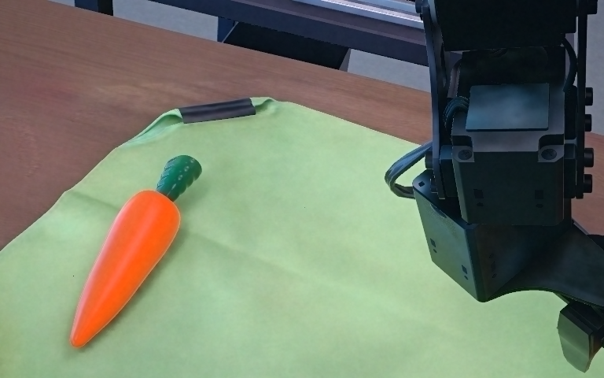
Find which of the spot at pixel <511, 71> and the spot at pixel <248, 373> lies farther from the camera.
the spot at pixel <248, 373>

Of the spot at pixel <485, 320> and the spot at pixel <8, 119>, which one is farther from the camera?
the spot at pixel <8, 119>

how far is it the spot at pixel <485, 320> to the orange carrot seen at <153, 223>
6.9 inches

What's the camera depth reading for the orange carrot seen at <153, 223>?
14.7 inches

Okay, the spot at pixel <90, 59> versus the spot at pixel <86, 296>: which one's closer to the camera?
the spot at pixel <86, 296>

